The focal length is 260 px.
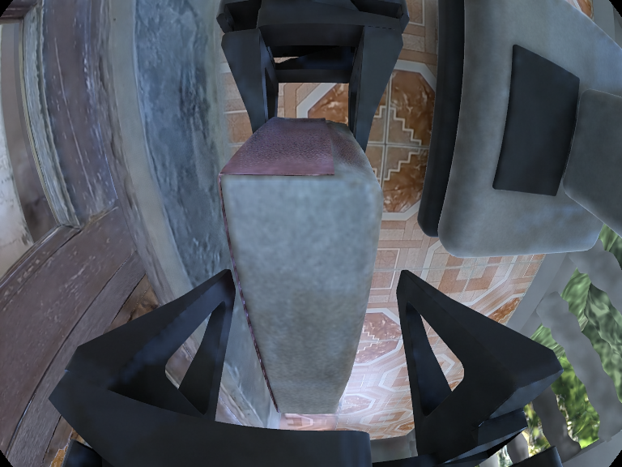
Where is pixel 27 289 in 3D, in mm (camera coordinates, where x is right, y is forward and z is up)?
(-209, 106, -41)

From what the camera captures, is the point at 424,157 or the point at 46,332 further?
the point at 424,157

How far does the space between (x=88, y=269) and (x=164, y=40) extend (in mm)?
269

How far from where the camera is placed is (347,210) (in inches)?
2.73

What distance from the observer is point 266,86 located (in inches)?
5.39

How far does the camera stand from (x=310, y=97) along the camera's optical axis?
412mm

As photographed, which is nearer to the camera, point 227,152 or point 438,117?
point 438,117

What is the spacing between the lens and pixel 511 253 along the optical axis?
0.36 m

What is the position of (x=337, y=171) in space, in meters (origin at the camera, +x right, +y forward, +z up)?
(0.007, 0.068, 0.016)

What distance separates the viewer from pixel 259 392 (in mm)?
706

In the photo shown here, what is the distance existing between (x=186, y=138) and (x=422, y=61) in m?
0.41

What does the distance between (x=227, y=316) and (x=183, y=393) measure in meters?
0.04

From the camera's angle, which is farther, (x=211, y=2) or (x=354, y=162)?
(x=211, y=2)

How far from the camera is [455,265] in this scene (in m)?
0.61

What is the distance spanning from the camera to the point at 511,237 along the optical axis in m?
0.34

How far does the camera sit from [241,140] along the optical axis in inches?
17.80

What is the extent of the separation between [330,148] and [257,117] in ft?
0.18
